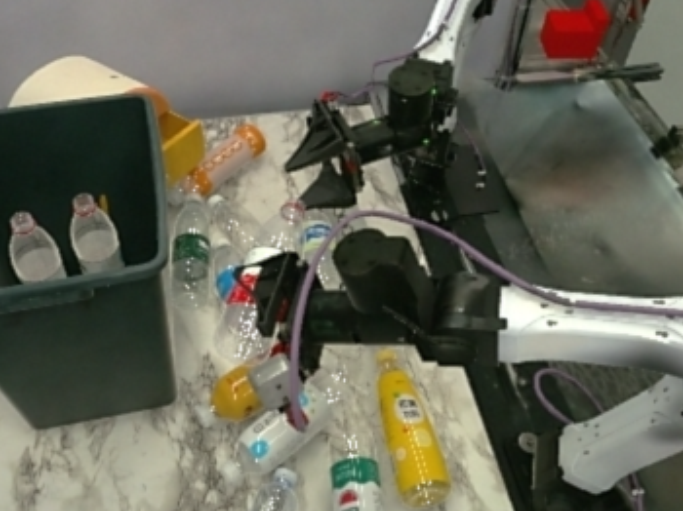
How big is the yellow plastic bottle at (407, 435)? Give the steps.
Real size ≈ 21.2 cm
Edges: (381, 356), (431, 506)
Size in the image = sqrt((431 - 381)^2 + (506 - 356)^2) = 158 px
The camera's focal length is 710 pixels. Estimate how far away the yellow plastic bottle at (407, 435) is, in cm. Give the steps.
Depth = focal length * real size / size in the image = 710 * 21.2 / 158 = 95.3 cm
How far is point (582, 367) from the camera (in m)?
1.064
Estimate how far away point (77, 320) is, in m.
0.808
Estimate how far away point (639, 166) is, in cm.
137.1
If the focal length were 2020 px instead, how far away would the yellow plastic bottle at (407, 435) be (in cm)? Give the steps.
Depth = focal length * real size / size in the image = 2020 * 21.2 / 158 = 271.0 cm
